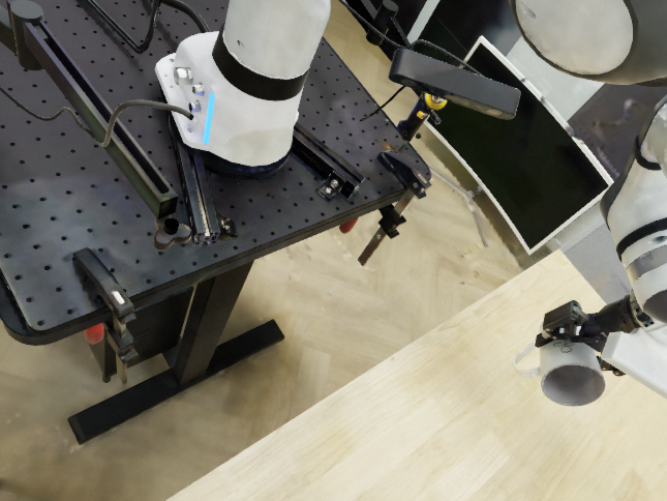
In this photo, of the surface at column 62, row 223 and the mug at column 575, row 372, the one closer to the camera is the surface at column 62, row 223.
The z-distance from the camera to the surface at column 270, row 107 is 0.64 metres.
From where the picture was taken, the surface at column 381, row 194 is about 0.83 metres away.
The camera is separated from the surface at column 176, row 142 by 0.70 metres.
